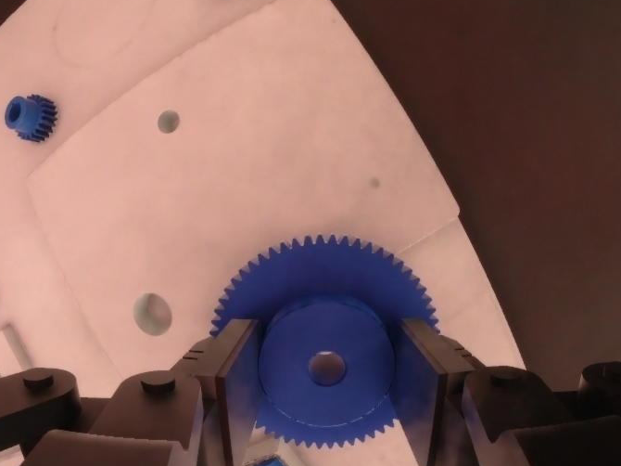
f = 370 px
From where this photo was taken, how far away is the small blue gear at (36, 112)? (Unit: inches) Tell me briefly. About 5.0 inches.
Order the spot at pixel (487, 358) and the large blue gear at (320, 299) by distance to the camera: which is closest? Tell me briefly. The large blue gear at (320, 299), I think.
Looking at this photo, what's the depth of the spot at pixel (160, 167)? (Unit: inches) Answer in a sentence. That's 5.0 inches.
what depth is the spot at pixel (378, 310) at
(Unit: inches) Answer in a sentence. I'd say 3.6 inches.
So how far away from us is the spot at pixel (557, 381) in this picture? (Unit: inches) Tell me briefly. Roughly 6.0 inches from the viewpoint.
Work out how far the spot at pixel (470, 151) is from the camera's viewpoint. (Unit: inches) Tell me briefly. 5.6 inches.
